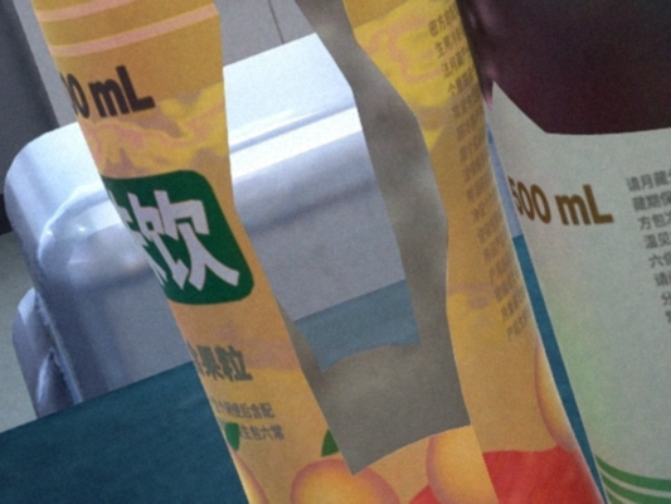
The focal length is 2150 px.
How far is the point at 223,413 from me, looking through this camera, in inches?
14.4 inches
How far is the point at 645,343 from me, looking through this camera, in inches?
13.6 inches
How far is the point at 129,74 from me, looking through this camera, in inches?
13.2 inches
